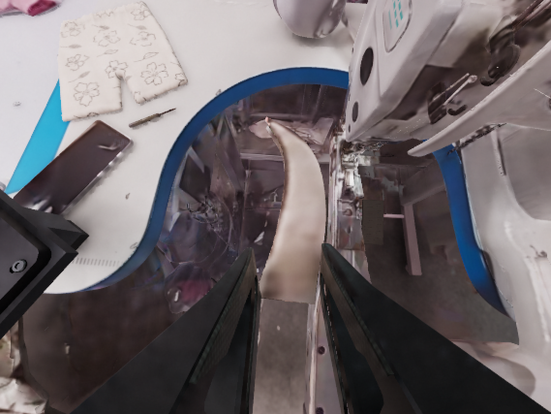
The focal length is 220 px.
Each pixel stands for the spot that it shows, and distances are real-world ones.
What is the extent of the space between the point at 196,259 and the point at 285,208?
2.407 ft

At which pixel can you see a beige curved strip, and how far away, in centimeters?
(282, 279), 9.9 centimeters

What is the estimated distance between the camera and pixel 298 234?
4.08 inches

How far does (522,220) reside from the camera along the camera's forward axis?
258 millimetres

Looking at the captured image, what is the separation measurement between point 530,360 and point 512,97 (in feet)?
1.097

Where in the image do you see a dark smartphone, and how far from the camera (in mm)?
(74, 160), 323 mm

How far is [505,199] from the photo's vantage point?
26.7 cm

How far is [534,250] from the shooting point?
0.821 ft

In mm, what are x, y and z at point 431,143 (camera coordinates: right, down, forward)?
(85, -35, 114)

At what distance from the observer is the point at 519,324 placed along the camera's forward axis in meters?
0.265

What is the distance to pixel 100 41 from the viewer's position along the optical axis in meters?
0.384

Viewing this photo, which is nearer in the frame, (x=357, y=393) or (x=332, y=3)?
(x=357, y=393)

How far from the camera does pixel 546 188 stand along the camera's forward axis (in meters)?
0.229

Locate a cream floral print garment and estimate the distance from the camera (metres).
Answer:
[137,45], 0.381 metres

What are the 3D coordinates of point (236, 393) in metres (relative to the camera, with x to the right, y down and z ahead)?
(-0.012, 0.058, 0.072)

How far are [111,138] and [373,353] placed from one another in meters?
0.417

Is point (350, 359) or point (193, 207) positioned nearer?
point (350, 359)

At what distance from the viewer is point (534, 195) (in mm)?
241

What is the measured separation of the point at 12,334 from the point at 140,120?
0.370 meters

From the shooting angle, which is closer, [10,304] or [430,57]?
[430,57]
